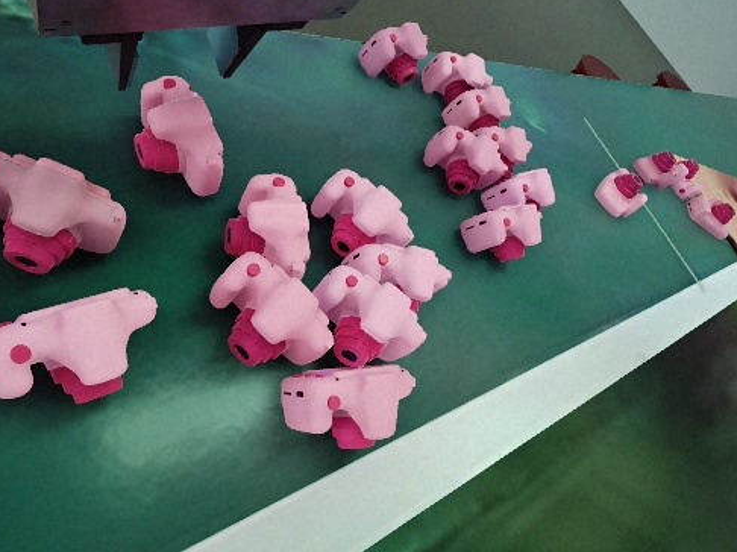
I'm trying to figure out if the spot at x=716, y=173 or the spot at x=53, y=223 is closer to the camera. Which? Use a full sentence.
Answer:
From the camera's viewpoint, the closer of the spot at x=716, y=173 and the spot at x=53, y=223 is the spot at x=53, y=223.
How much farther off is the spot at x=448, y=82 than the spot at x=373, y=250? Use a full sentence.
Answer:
From the viewpoint, the spot at x=448, y=82 is farther than the spot at x=373, y=250 by approximately 0.237 m.
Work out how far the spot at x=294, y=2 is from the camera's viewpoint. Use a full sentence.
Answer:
The camera is separated from the spot at x=294, y=2 by 0.238 m.
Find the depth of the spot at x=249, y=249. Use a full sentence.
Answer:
The spot at x=249, y=249 has a depth from the camera of 0.322 m.
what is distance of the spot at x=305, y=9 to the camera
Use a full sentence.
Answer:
The camera is separated from the spot at x=305, y=9 by 0.249 m.
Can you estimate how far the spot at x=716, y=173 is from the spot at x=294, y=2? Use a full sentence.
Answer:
Measured point to point, the spot at x=294, y=2 and the spot at x=716, y=173 are 1.083 m apart.
